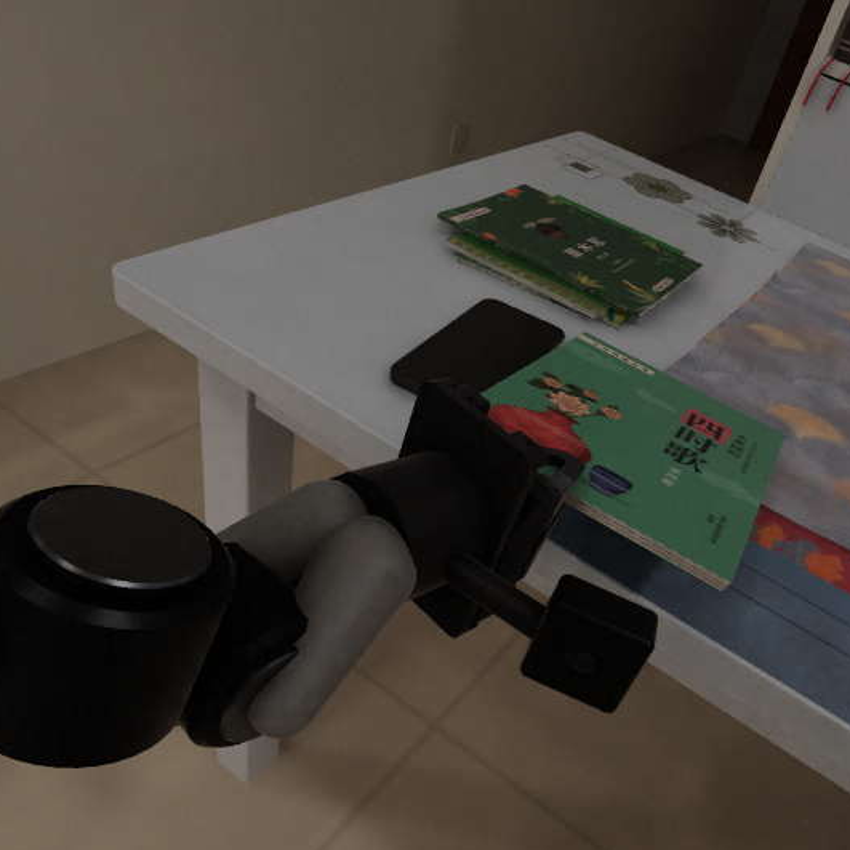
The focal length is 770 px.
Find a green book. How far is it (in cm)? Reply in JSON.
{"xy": [663, 450], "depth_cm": 46.4}
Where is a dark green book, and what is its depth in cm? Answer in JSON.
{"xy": [601, 245], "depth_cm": 80.0}
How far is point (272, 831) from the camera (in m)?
1.025
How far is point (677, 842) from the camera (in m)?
1.148
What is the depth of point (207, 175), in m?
1.705
